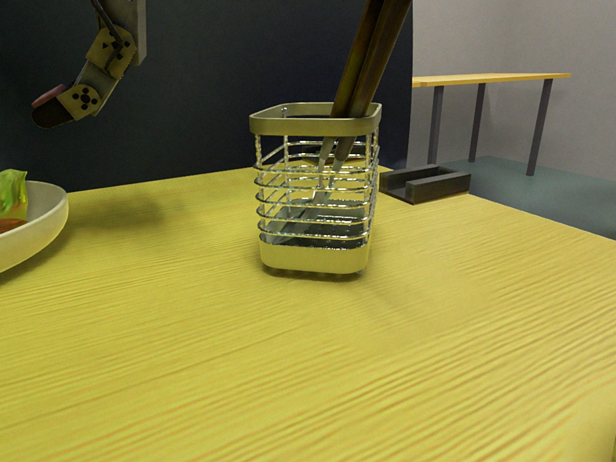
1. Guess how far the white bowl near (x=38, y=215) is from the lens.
about 369 mm
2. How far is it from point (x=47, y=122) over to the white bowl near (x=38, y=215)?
about 124 mm
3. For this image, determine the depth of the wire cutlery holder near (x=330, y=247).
about 288 mm
